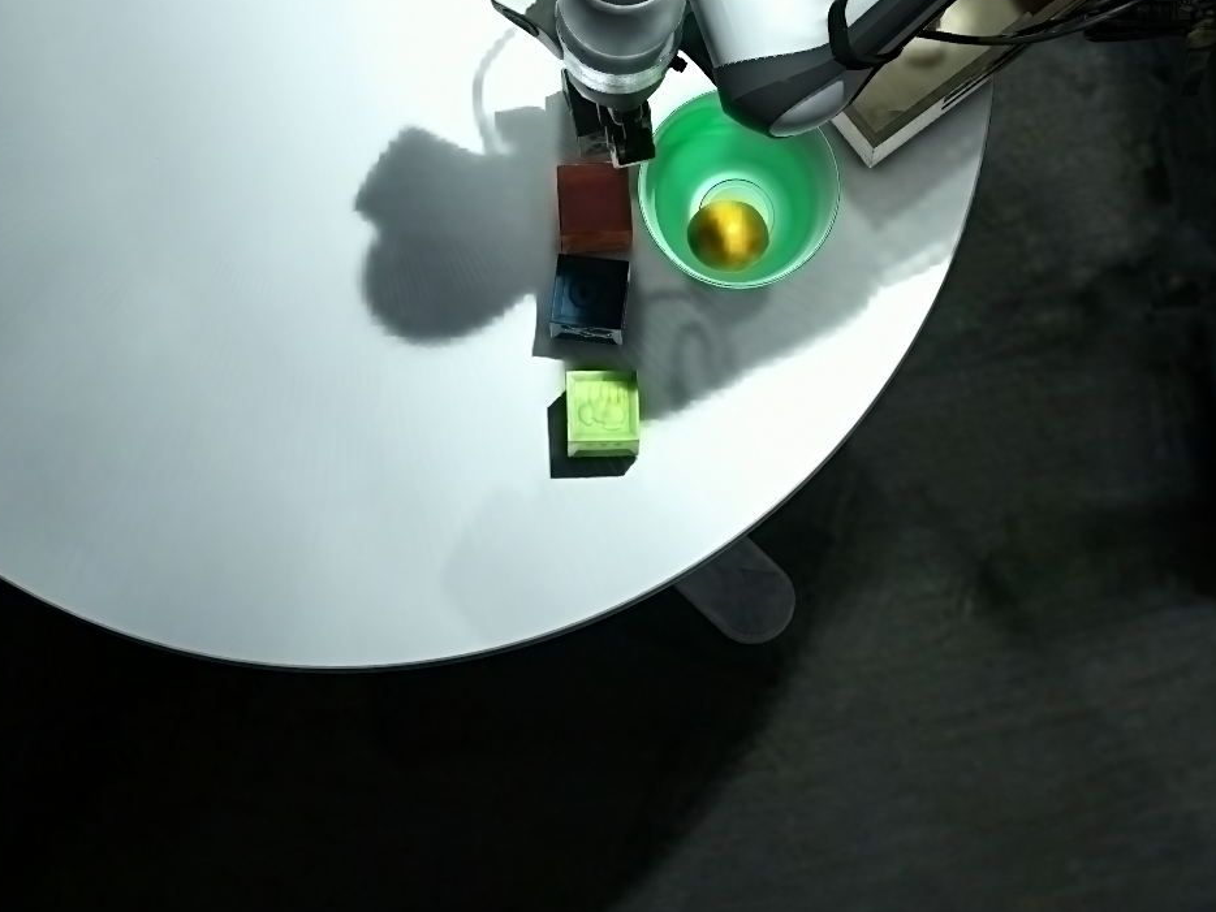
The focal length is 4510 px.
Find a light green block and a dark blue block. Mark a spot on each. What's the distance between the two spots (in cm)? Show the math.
Light green block: pixel (591, 403), depth ≈ 334.8 cm
Dark blue block: pixel (594, 303), depth ≈ 336.6 cm
Difference across the image ≈ 7.5 cm
Depth difference = 336.6 − 334.8 = 1.8 cm
Total distance = √(difference across the image² + depth difference²) = √(7.5² + 1.8²) = 7.7 cm
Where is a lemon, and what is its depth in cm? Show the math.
Position in the image: (738, 247)
Opposite edges: (700, 208), (754, 262)
Size in the image = √((754 − 700)² + (262 − 208)²) = 76 px
Real size ≈ 5.8 cm
Distance from the camera = focal length × real size ÷ size in the image = 4510 × 5.8 ÷ 76 = 344.2 cm
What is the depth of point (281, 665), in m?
3.366
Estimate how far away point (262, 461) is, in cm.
339.9
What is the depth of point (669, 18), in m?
3.013
